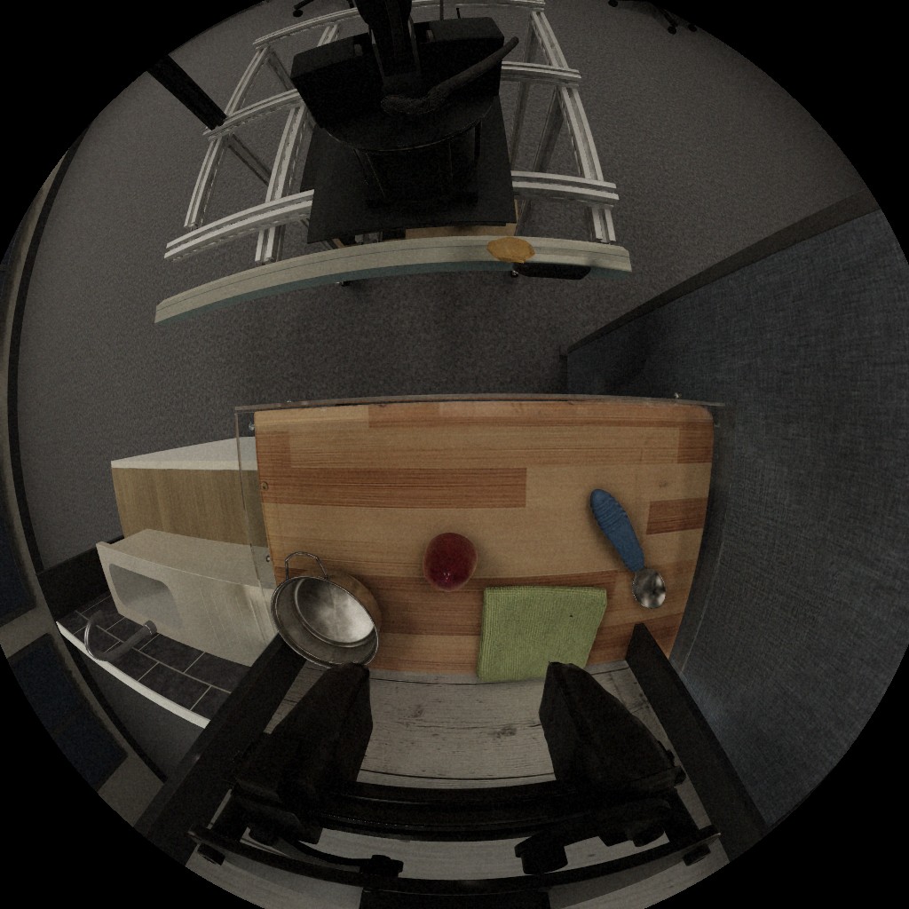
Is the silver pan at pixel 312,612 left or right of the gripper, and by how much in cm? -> Left 13.4cm.
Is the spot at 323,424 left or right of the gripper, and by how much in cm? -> Left 10.3cm.
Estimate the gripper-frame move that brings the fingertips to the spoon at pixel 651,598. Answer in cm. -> Right 17.8cm, down 6.9cm and forward 16.9cm.
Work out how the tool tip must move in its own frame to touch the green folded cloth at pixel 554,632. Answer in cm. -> Right 8.6cm, down 9.2cm and forward 17.2cm.
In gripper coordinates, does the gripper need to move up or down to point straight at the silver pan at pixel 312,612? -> Down.
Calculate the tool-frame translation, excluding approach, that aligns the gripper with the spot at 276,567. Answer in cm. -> Left 16.4cm and down 4.1cm.
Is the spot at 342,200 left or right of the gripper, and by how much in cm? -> Left 9.4cm.
